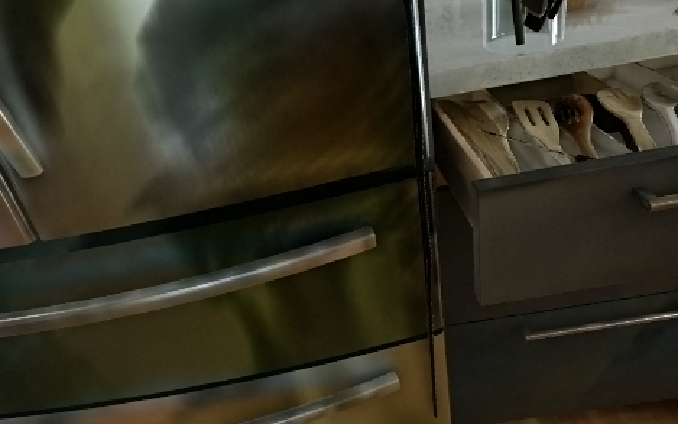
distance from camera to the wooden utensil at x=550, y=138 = 79 cm
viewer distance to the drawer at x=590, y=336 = 107 cm
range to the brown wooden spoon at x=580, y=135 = 77 cm
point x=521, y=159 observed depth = 81 cm
